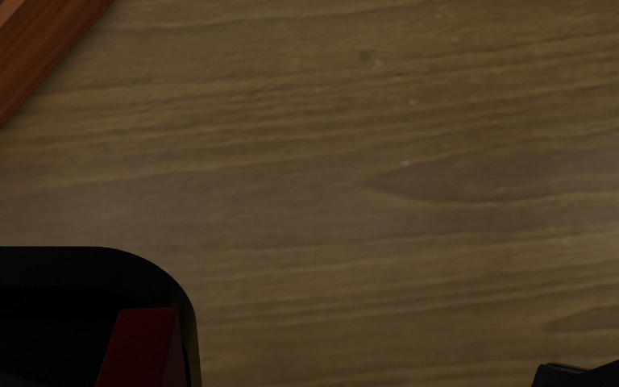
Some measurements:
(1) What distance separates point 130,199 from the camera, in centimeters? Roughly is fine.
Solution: approx. 30 centimeters
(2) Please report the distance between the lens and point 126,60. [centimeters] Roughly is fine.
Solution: approx. 31 centimeters
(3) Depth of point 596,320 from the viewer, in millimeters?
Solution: approx. 290 millimeters
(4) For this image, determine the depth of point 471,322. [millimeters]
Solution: approx. 291 millimeters
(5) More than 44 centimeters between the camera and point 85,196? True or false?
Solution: false
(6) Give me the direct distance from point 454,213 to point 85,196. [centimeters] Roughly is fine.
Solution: approx. 16 centimeters
